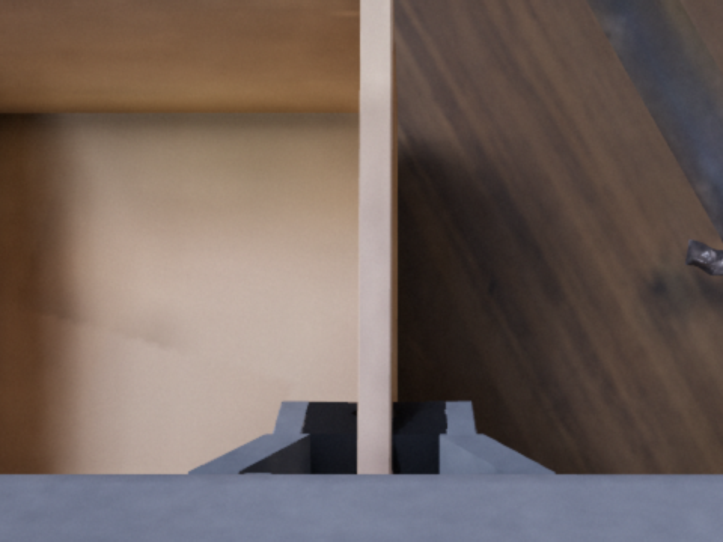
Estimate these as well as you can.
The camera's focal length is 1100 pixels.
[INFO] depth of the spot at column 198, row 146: 28.1 cm.
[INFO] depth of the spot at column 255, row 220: 27.8 cm.
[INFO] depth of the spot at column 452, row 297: 29.6 cm.
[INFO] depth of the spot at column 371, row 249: 18.9 cm.
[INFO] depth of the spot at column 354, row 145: 28.0 cm.
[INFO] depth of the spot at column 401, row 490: 14.5 cm.
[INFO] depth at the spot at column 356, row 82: 25.6 cm.
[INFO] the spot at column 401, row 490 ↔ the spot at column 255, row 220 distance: 14.3 cm.
